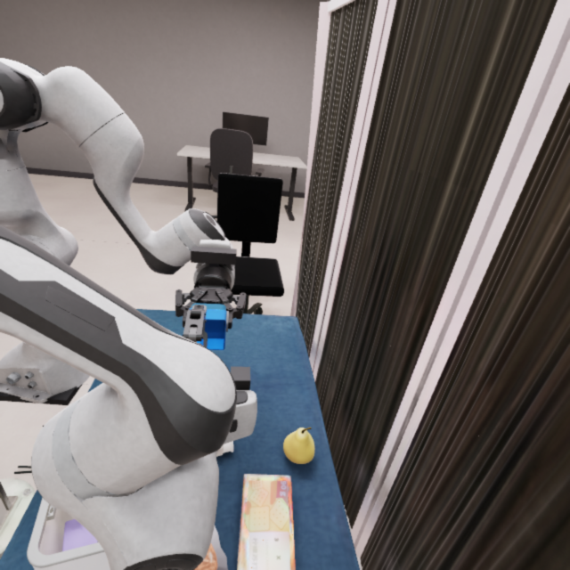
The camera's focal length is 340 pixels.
Between the surface at (250, 397) and the yellow pear at pixel (303, 452), which is further from where the shot was taken?
Answer:
The yellow pear at pixel (303, 452).
I need to know which is nearer the camera, the surface at (60, 230) or the surface at (69, 438).
Answer:
The surface at (69, 438).
How far does the camera sit from the surface at (67, 473)? A rough figure will do.
Answer:
Approximately 0.26 metres.
Now find how far the surface at (250, 397) is from the yellow pear at pixel (303, 452). A rough figure will do.
Answer:
Approximately 0.39 metres.
i need the depth for the surface at (217, 528)
A rough figure will do.
Answer:
Approximately 0.63 metres.
Estimate the distance between the camera and the surface at (330, 500). A rough figure will do.
Answer:
Approximately 0.70 metres.
quick q: the surface at (269, 233) under 4 metres from the cam?
Answer:
Yes.
